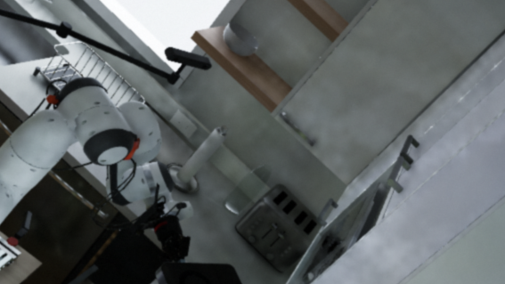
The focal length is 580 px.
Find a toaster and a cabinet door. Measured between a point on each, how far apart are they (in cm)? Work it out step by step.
Toaster: pixel (280, 229), depth: about 239.9 cm
Cabinet door: pixel (463, 9), depth: about 197.9 cm
Difference in the image plane: about 101.0 cm
Depth difference = 239.9 - 197.9 = 42.0 cm
Straight-line distance = sqrt(difference in the image plane^2 + depth difference^2) = sqrt(101.0^2 + 42.0^2) = 109.4 cm
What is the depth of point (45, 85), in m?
2.255
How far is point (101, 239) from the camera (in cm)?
220.2
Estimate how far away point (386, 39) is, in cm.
207.1
